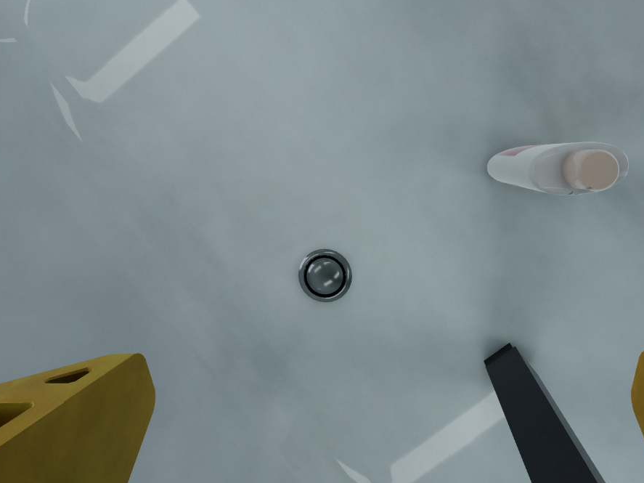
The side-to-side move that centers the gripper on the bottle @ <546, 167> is 12.5 cm to the right.
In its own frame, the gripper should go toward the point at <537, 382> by 15.5 cm to the right and 29.0 cm down.
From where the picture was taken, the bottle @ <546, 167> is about 36.3 cm away.
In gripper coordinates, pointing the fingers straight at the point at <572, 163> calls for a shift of 13.5 cm to the right and 5.4 cm down.
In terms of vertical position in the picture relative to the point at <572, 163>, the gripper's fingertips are further down.
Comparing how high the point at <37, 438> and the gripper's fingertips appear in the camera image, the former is lower.
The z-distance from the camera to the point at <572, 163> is 33.9 cm.
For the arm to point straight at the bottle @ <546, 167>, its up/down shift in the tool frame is 6.5 cm down.
